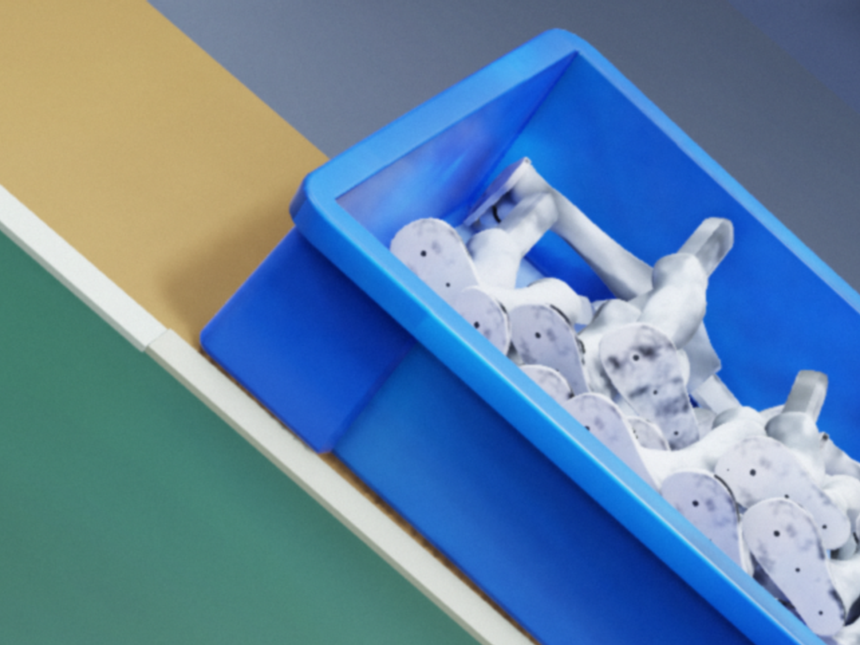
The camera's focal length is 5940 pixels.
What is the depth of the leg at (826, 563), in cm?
406.7
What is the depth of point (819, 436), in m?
3.956
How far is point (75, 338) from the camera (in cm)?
375.6
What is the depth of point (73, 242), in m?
3.835
